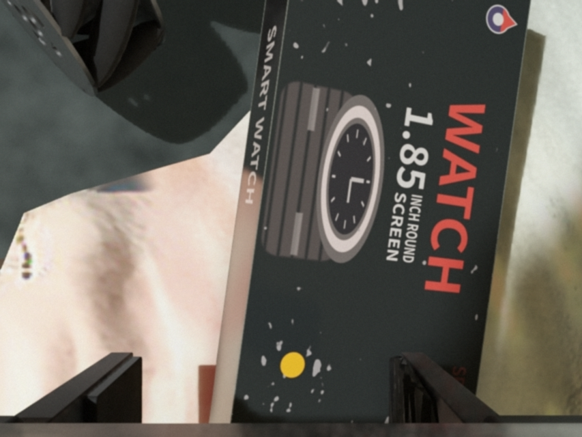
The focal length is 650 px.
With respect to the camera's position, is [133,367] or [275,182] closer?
[133,367]

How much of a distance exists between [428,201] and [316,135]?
0.048m

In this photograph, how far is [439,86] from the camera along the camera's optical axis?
9.17 inches

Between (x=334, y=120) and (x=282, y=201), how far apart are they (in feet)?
0.108

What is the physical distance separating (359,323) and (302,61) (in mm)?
91

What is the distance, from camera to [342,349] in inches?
8.88

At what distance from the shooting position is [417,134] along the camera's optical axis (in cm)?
23.1

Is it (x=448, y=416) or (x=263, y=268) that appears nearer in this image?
(x=448, y=416)

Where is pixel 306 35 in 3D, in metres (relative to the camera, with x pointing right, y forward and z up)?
(0.005, 0.215, 0.061)

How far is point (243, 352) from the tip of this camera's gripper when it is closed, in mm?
29

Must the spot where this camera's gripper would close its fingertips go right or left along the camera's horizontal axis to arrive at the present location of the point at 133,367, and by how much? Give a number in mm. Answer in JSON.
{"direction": "left", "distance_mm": 36}

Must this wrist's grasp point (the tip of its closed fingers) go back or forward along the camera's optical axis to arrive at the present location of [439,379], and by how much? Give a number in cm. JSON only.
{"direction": "back", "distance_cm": 3.3}

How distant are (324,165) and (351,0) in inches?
2.23

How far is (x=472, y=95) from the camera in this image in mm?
238

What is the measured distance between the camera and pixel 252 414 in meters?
0.216

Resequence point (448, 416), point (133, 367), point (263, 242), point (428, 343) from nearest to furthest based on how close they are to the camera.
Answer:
1. point (448, 416)
2. point (133, 367)
3. point (263, 242)
4. point (428, 343)

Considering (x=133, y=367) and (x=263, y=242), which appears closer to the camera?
(x=133, y=367)

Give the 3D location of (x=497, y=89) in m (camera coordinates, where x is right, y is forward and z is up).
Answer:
(0.076, 0.241, 0.048)

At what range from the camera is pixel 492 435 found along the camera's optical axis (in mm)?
91

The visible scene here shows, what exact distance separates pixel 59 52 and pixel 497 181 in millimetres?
409

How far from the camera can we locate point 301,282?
21.9 centimetres

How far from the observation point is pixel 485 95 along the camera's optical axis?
9.43 inches

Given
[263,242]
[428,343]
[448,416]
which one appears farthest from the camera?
[428,343]

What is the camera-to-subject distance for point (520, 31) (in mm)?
243

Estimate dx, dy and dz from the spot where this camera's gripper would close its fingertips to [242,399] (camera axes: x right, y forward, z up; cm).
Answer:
(-0.9, 2.6, -0.7)

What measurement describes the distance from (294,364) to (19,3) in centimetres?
42.3

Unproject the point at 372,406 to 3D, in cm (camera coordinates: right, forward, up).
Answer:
(2.9, 23.0, -6.6)
